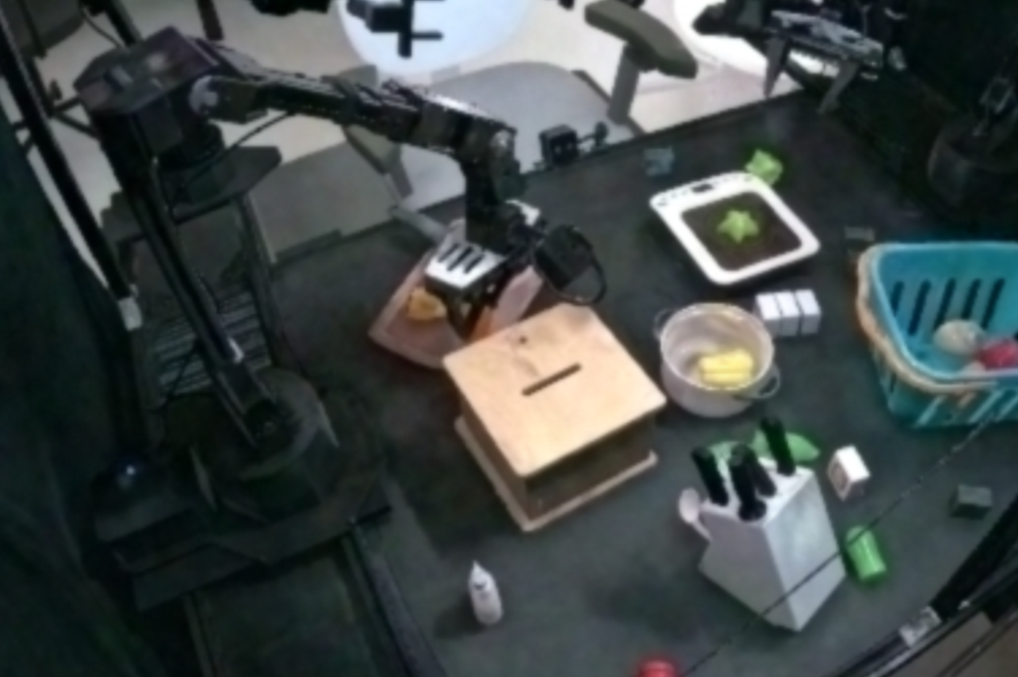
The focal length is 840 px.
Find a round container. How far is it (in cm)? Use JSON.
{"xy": [726, 337], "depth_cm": 91.2}
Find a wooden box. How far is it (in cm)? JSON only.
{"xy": [550, 366], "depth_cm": 76.1}
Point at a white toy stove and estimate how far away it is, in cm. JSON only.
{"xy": [694, 223], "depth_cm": 99.5}
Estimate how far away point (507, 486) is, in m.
0.789
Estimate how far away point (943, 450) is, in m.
0.836
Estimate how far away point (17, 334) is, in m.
0.618
